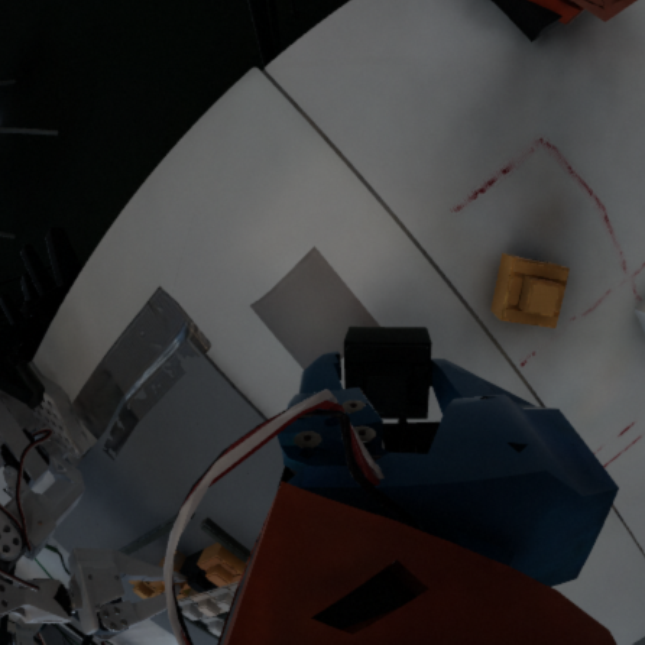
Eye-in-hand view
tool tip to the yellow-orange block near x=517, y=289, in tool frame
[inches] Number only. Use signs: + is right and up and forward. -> +2.5, +0.9, +1.1
